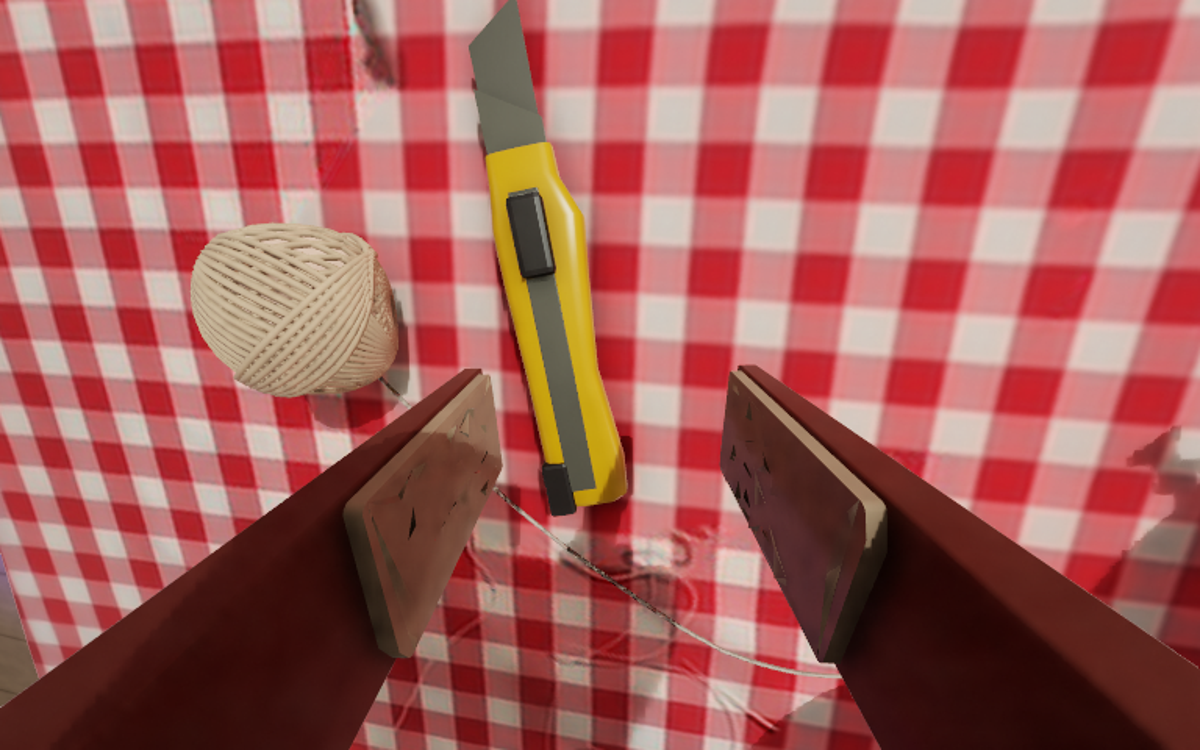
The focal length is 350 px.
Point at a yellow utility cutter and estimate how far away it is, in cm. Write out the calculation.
Location: (558, 353)
Opposite edges: (495, 15), (595, 504)
Apparent span = sqrt((595 - 495)^2 + (504 - 15)^2) = 499 px
True span: about 16.6 cm
Distance from the camera = focal length * true span / apparent span = 350 * 16.6 / 499 = 11.6 cm
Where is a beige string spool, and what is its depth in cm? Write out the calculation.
Location: (336, 325)
Opposite edges: (286, 223), (302, 395)
Apparent span = sqrt((302 - 286)^2 + (395 - 223)^2) = 173 px
True span: about 5.0 cm
Distance from the camera = focal length * true span / apparent span = 350 * 5.0 / 173 = 10.1 cm
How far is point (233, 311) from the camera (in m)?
0.088
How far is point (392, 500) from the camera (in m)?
0.038
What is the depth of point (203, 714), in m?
0.022
